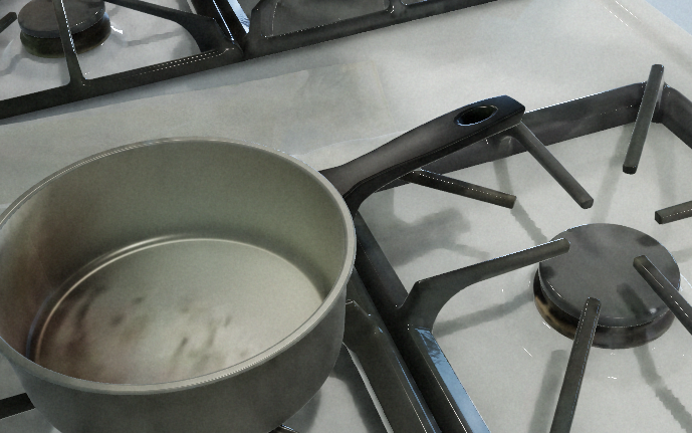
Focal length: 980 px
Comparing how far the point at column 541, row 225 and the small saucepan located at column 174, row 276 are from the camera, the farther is the point at column 541, row 225.
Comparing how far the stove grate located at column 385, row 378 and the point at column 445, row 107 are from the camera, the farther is the point at column 445, row 107.
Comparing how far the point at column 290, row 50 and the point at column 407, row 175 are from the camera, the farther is the point at column 290, row 50.
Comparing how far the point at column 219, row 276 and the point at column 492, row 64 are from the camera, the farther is the point at column 492, row 64.
